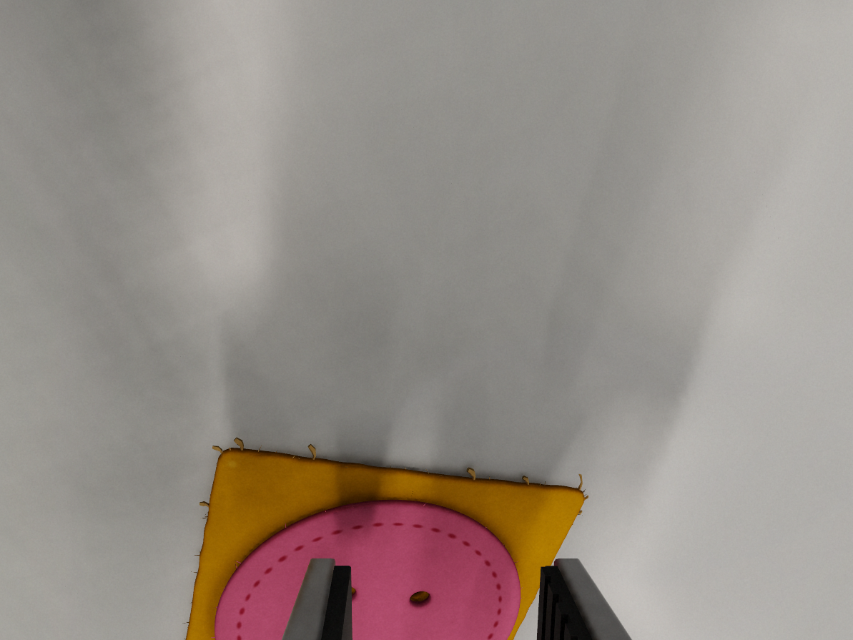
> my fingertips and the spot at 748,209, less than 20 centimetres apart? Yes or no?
yes
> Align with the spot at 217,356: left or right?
left
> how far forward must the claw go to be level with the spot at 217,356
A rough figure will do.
2 centimetres
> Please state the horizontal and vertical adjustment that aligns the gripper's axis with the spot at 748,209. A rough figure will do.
right 7 centimetres, then up 7 centimetres
